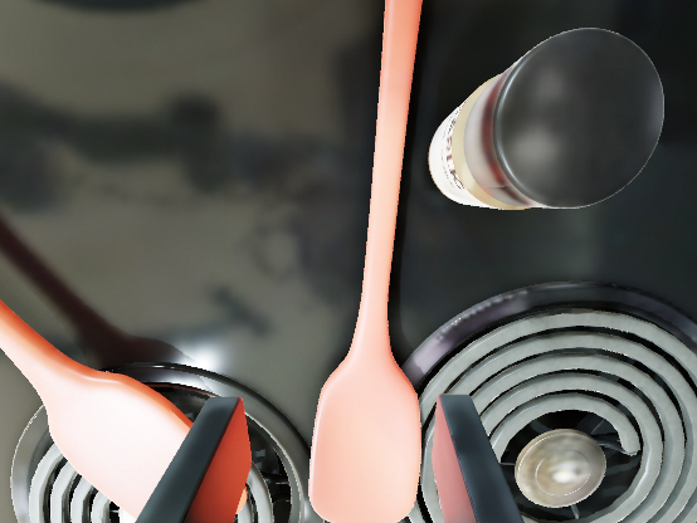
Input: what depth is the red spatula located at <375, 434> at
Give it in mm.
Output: Looks like 177 mm.
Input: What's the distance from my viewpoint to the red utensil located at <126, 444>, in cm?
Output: Looks like 17.5 cm.
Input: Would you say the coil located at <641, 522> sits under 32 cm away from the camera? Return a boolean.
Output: true
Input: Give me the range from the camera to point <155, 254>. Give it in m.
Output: About 0.177 m from the camera.
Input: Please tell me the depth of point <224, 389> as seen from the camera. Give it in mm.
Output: The depth is 187 mm.
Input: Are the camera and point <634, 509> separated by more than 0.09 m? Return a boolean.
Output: true
